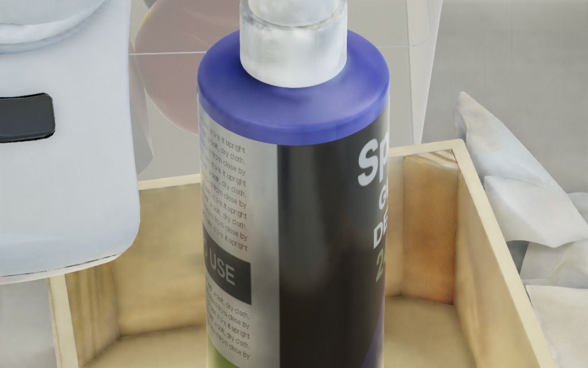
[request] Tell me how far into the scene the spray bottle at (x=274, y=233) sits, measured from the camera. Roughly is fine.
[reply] 57 cm
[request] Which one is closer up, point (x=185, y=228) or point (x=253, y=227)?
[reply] point (x=253, y=227)
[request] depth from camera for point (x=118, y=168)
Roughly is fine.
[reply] 49 cm
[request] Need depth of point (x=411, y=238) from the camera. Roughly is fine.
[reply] 69 cm
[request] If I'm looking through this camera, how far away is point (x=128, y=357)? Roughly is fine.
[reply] 68 cm
